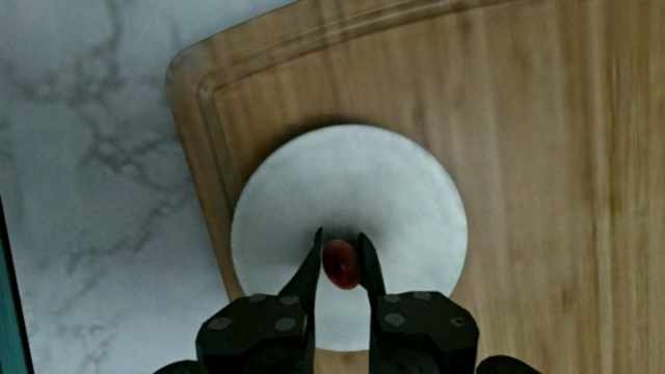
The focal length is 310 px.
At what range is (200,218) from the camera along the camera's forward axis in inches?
7.91

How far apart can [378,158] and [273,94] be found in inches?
2.75

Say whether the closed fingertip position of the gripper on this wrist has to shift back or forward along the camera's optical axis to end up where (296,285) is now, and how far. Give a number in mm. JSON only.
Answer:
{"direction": "back", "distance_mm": 47}

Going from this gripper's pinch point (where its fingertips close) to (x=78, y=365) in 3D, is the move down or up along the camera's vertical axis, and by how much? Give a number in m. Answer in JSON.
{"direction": "down", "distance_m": 0.098}

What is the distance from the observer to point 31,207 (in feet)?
0.657

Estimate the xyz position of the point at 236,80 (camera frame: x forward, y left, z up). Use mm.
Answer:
(165, 52, 57)

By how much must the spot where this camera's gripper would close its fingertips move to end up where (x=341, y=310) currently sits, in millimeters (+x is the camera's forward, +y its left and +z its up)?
(7, -1, -30)

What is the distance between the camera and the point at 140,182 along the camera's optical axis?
197 millimetres

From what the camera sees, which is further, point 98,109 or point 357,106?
point 98,109

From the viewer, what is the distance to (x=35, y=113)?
18.9cm

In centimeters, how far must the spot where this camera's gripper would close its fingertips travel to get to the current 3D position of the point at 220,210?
7.8

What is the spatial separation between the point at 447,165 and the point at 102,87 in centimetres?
21.0

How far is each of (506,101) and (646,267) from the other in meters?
0.134

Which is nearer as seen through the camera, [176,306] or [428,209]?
[428,209]

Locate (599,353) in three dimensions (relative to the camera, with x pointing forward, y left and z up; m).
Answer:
(0.194, -0.169, -0.106)

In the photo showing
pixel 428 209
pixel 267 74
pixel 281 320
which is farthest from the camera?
pixel 267 74

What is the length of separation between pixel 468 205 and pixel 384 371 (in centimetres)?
13.6

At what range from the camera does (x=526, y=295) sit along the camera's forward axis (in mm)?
187

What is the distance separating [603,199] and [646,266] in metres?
0.052

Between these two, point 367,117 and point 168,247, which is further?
point 168,247

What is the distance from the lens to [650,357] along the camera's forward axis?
0.195 metres

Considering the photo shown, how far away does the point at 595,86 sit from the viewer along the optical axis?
0.536ft

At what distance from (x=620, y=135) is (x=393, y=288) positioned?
0.497 ft

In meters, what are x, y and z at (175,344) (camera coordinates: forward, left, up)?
(0.219, 0.113, -0.113)

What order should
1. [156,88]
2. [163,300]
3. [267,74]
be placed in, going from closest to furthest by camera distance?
[267,74] → [156,88] → [163,300]

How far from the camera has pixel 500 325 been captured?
19.1 centimetres

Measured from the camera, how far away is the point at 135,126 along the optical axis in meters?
0.190
